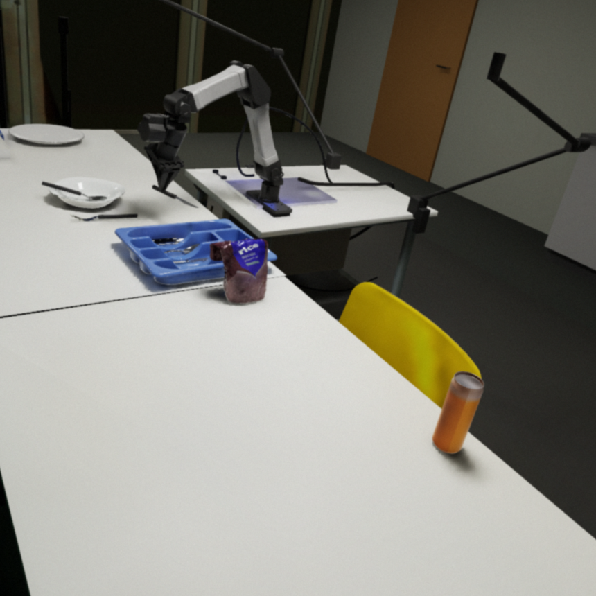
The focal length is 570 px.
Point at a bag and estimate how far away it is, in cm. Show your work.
Location: (253, 254)
Edge pixels: (239, 240), (239, 303)
Size in pixels = 303 - 240 = 63 px
Physical size ~ 14.9 cm
Distance = focal length * physical size / size in pixels = 570 * 14.9 / 63 = 134.8 cm
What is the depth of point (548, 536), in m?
0.865
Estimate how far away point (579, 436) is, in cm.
230.6
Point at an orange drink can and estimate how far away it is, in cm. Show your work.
Location: (447, 429)
Edge pixels: (443, 451), (471, 373)
Size in pixels = sqrt((471 - 443)**2 + (451 - 373)**2) = 83 px
Physical size ~ 14.6 cm
Distance = focal length * physical size / size in pixels = 570 * 14.6 / 83 = 100.3 cm
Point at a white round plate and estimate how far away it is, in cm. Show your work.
Location: (66, 134)
Edge pixels: (9, 134), (83, 134)
Size in pixels = 83 - 9 = 74 px
Physical size ~ 28.3 cm
Distance = focal length * physical size / size in pixels = 570 * 28.3 / 74 = 218.0 cm
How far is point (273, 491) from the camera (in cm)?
86.3
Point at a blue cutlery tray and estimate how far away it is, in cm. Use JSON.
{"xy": [153, 260], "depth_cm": 138.1}
